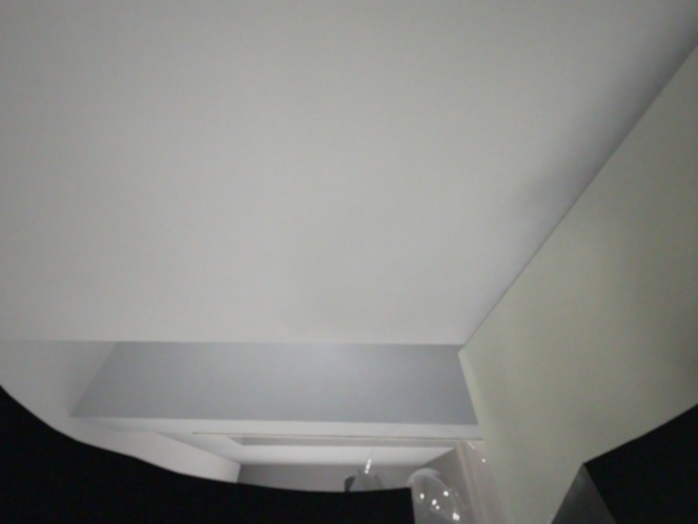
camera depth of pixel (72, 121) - 12.0 inches.
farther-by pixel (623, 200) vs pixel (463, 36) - 1.9 inches.
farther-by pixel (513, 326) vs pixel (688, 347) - 9.9 inches.
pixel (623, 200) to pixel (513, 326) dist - 10.7 inches.
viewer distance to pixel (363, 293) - 21.6 inches.
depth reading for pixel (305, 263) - 18.9 inches.
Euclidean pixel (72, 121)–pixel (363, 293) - 19.1 inches.
